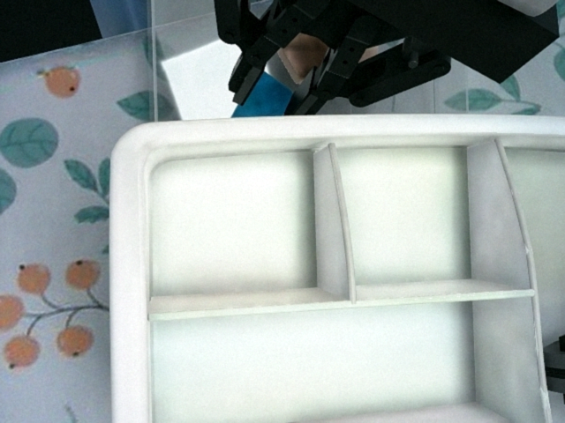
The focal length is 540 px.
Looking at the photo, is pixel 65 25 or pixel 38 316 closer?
pixel 38 316

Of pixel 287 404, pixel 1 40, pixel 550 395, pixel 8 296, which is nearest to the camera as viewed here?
pixel 287 404

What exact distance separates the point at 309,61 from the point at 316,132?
0.209 m

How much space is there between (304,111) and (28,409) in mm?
254

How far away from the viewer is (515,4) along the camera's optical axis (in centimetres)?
15.3

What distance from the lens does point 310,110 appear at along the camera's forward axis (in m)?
0.324

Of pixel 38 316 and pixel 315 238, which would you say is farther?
pixel 38 316

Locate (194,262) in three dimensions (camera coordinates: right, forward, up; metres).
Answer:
(-0.029, 0.177, -0.017)

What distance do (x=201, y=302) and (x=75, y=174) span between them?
0.742ft

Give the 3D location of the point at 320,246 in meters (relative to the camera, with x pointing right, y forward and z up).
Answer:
(0.013, 0.180, -0.012)

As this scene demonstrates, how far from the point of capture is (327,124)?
164mm

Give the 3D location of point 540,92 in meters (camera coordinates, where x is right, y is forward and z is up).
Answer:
(0.203, 0.424, 0.094)

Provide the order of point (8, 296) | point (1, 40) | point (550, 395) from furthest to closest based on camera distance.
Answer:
point (1, 40) > point (8, 296) > point (550, 395)

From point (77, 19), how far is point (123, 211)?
57.7cm

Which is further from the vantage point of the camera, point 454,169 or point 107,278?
point 107,278

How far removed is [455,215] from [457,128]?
0.039 meters

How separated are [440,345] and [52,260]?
253 mm

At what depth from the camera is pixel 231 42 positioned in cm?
28.3

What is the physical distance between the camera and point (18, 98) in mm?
340

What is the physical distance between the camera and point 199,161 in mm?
179

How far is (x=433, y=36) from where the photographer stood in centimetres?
17.7

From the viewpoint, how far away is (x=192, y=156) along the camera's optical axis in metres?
0.178

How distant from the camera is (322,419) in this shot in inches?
7.18
